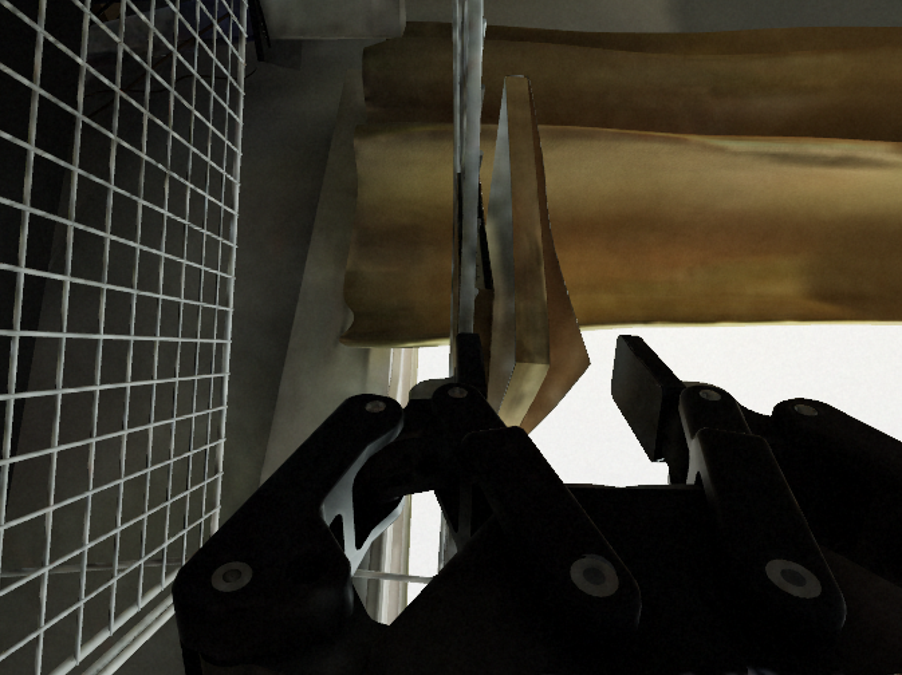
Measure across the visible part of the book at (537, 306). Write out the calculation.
Physical size: about 12.6 cm
Edge pixels: (536, 119), (539, 424)
Size in pixels = sqrt((539 - 536)^2 + (424 - 119)^2) = 305 px
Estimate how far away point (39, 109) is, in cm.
47.4
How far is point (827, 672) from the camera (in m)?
0.06
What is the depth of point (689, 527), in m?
0.09
